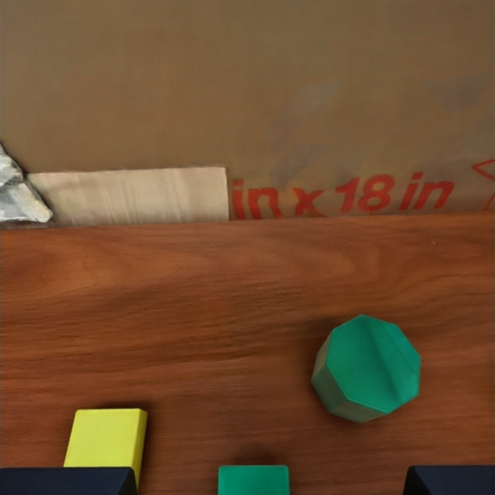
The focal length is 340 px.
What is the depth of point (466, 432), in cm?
16.3
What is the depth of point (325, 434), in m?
0.163
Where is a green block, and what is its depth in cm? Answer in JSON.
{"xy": [359, 370], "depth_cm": 14.0}
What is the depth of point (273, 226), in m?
0.228
